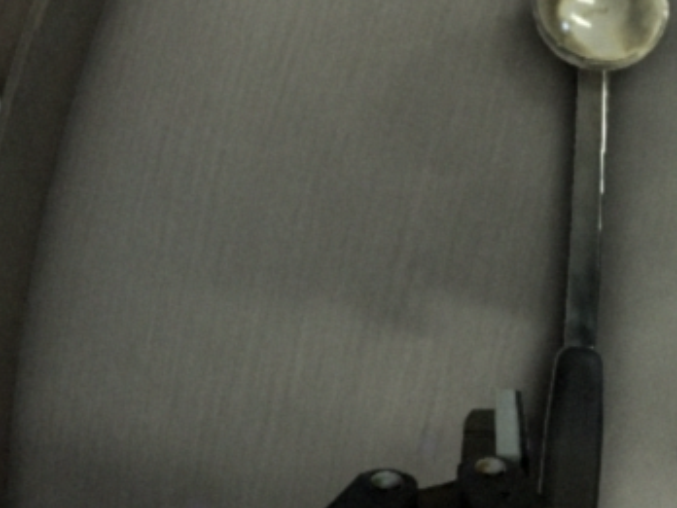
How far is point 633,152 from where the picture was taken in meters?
0.20

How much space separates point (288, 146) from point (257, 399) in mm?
87

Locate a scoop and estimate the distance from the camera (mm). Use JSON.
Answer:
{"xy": [598, 2], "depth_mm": 205}

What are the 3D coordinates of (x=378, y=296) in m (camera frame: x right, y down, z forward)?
(0.013, 0.014, 0.223)

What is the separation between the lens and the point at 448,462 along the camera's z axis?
0.21m

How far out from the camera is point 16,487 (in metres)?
0.26

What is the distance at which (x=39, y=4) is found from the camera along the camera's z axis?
0.23 metres

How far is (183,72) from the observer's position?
247mm

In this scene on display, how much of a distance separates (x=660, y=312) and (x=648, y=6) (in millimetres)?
100

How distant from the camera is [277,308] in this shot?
23.2 cm

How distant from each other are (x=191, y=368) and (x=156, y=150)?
0.262 feet

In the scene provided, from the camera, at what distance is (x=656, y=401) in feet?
0.65

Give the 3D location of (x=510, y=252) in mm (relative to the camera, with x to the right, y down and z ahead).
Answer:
(55, -1, 212)

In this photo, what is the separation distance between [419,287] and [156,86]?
12.5cm

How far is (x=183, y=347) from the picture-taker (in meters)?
0.24

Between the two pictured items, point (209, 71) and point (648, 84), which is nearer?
point (648, 84)

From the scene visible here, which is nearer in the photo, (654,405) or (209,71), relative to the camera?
(654,405)

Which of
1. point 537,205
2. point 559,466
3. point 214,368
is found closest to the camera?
point 559,466
